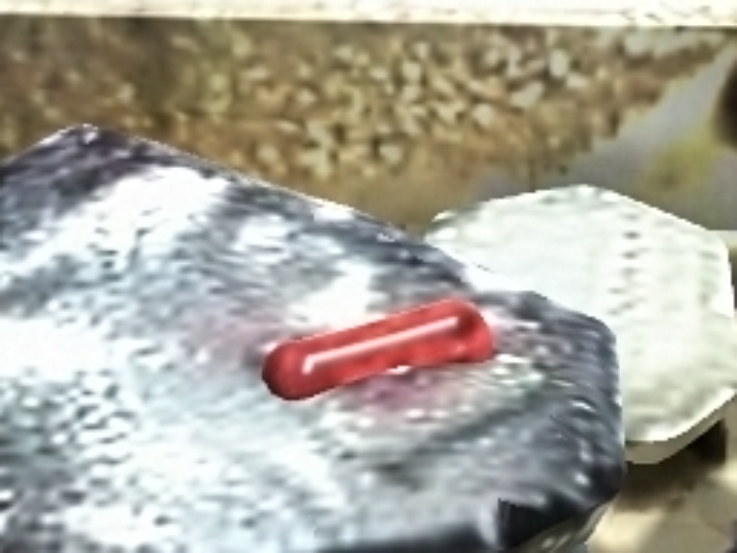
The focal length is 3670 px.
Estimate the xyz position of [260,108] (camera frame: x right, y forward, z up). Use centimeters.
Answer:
(-1.3, 43.7, 2.0)

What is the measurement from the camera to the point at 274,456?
345mm

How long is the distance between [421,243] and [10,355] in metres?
0.047

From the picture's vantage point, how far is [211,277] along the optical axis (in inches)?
14.51

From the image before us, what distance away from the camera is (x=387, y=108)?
0.436m

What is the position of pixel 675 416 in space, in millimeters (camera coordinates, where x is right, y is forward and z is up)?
(33, 396, -15)

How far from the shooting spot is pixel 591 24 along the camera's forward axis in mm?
426

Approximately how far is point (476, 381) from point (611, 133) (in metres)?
0.088

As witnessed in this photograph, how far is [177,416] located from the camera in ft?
1.156

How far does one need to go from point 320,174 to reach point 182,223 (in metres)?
0.066

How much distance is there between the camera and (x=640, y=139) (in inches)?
17.12

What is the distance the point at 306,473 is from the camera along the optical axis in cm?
34.2

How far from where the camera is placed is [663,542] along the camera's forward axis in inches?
15.53

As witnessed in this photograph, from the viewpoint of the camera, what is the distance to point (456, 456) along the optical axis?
0.341 metres

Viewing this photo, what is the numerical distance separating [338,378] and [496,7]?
0.089 m

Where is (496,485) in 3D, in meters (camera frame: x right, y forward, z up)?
(0.012, 0.337, -0.019)
